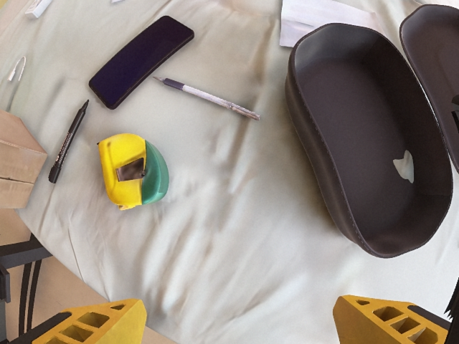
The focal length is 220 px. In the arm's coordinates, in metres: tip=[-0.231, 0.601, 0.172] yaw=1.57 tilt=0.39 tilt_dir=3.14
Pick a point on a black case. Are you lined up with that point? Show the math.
Black case: pixel (354, 151)
Where the gripper would land: (233, 241)
Offset right in the image ≈ 0.164 m
Offset up in the image ≈ 0.111 m
Image right, in the arm's axes = (cos(yaw), sin(yaw)) = (cos(1.57), sin(1.57)) = (0.001, 1.000)
Image up, in the arm's axes = (-sin(yaw), cos(yaw)) = (-1.000, 0.001)
Move = offset right × image right + offset up × image up = 0.164 × (0.001, 1.000) + 0.111 × (-1.000, 0.001) = (-0.111, 0.164) m
Target = tip + move = (-0.231, 0.601) + (-0.111, 0.164) = (-0.342, 0.765) m
Distance to move = √((-0.111)² + 0.164²) = 0.198 m
Lined up (within 0.02 m)? 0.198 ≥ 0.02, so no
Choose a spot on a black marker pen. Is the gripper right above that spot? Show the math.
Black marker pen: pixel (57, 170)
Where the gripper would land: (233, 241)
Offset right in the image ≈ -0.257 m
Offset up in the image ≈ 0.084 m
Image right, in the arm's axes = (cos(yaw), sin(yaw)) = (cos(1.57), sin(1.57)) = (0.001, 1.000)
Image up, in the arm's axes = (-sin(yaw), cos(yaw)) = (-1.000, 0.001)
Move = offset right × image right + offset up × image up = -0.257 × (0.001, 1.000) + 0.084 × (-1.000, 0.001) = (-0.084, -0.257) m
Target = tip + move = (-0.231, 0.601) + (-0.084, -0.257) = (-0.315, 0.344) m
Distance to move = √((-0.084)² + (-0.257)²) = 0.270 m
Lined up (within 0.02 m)? 0.270 ≥ 0.02, so no
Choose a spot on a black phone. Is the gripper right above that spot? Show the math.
Black phone: pixel (120, 73)
Where the gripper would land: (233, 241)
Offset right in the image ≈ -0.165 m
Offset up in the image ≈ 0.226 m
Image right, in the arm's axes = (cos(yaw), sin(yaw)) = (cos(1.57), sin(1.57)) = (0.001, 1.000)
Image up, in the arm's axes = (-sin(yaw), cos(yaw)) = (-1.000, 0.001)
Move = offset right × image right + offset up × image up = -0.165 × (0.001, 1.000) + 0.226 × (-1.000, 0.001) = (-0.226, -0.165) m
Target = tip + move = (-0.231, 0.601) + (-0.226, -0.165) = (-0.457, 0.436) m
Distance to move = √((-0.226)² + (-0.165)²) = 0.280 m
Lined up (within 0.02 m)? 0.280 ≥ 0.02, so no
